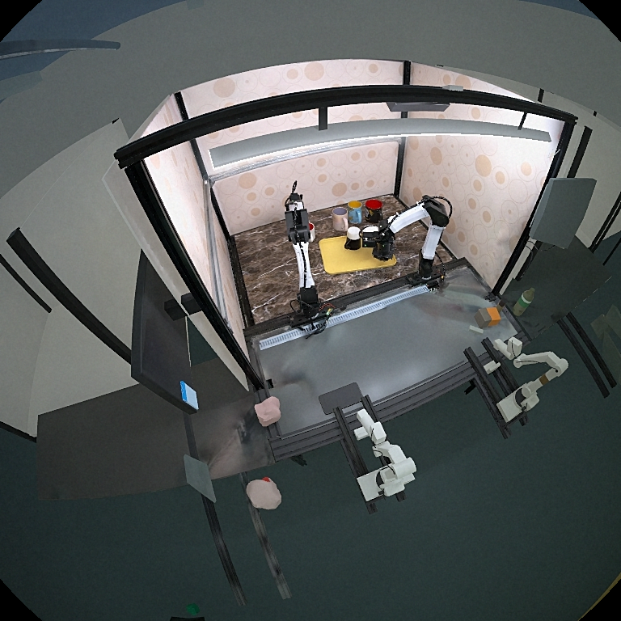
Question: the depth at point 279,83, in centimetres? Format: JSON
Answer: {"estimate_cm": 107.7}

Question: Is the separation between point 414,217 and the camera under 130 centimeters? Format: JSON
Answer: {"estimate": true}

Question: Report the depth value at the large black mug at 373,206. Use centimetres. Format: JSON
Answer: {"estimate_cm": 162.5}

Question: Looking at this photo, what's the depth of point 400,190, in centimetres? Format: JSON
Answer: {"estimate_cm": 180.6}

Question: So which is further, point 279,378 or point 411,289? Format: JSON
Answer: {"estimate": "point 411,289"}

